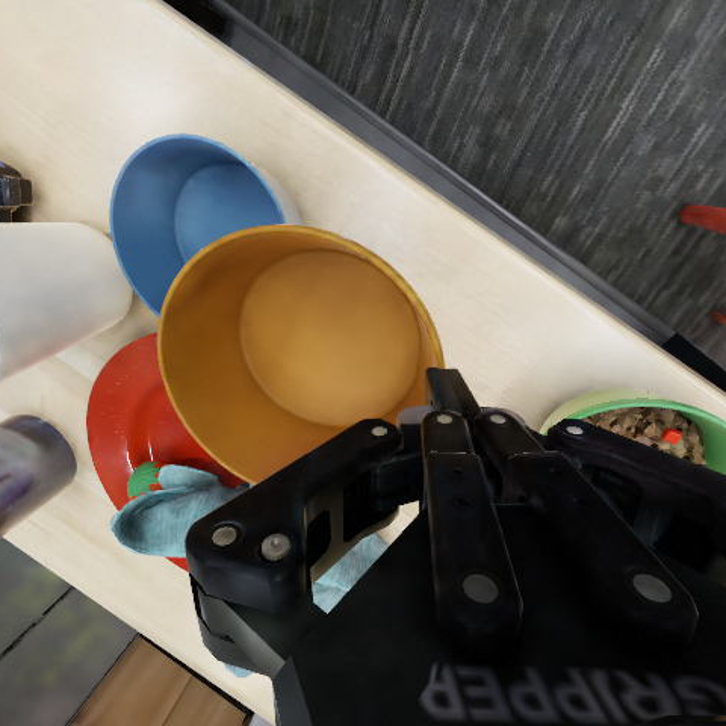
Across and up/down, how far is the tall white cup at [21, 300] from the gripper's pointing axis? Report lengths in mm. It's 221 mm to the left and 10 mm up.
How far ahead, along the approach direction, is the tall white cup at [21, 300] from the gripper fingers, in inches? 3.7 in more.
